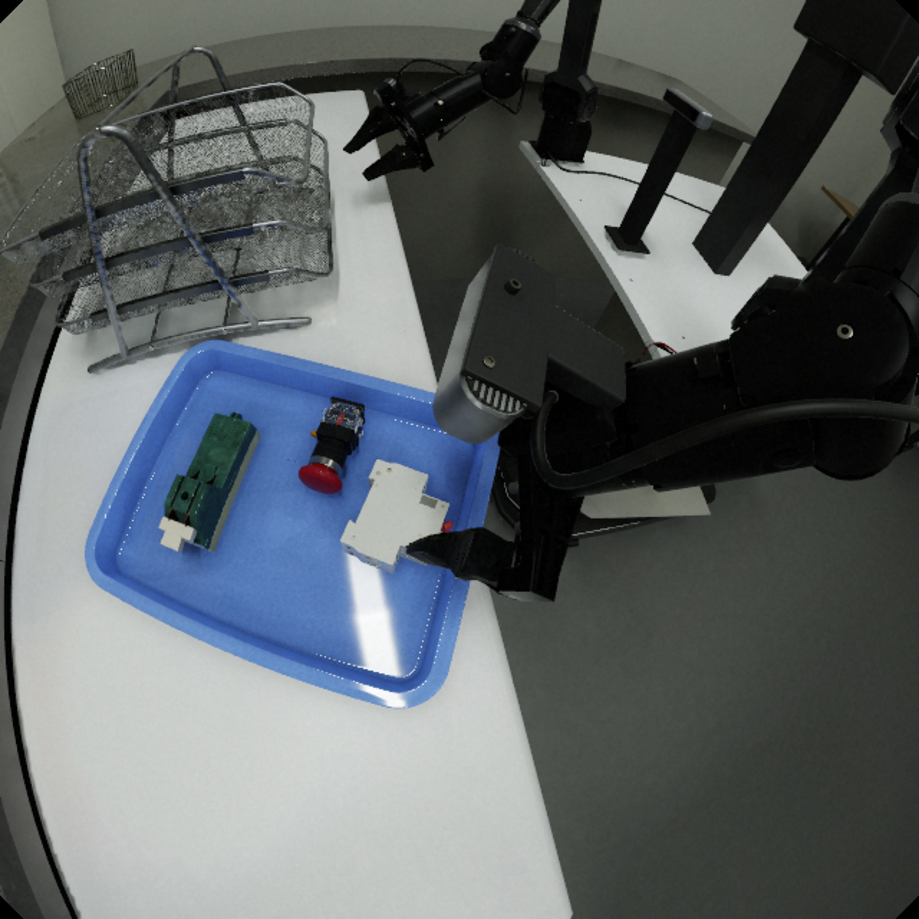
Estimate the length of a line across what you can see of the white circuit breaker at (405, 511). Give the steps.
Actual size ≈ 8.0 cm
Edge pixels: (380, 568), (423, 472)
Apparent size = √((423 − 380)² + (568 − 472)²) = 105 px
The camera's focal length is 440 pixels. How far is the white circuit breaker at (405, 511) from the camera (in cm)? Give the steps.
Distance = focal length × actual size / apparent size = 440 × 8.0 / 105 = 33.5 cm
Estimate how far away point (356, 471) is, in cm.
36.8
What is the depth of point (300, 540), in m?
0.335
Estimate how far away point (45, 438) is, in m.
0.330
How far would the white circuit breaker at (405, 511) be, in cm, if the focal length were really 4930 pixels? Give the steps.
Distance = focal length × actual size / apparent size = 4930 × 8.0 / 105 = 375.6 cm
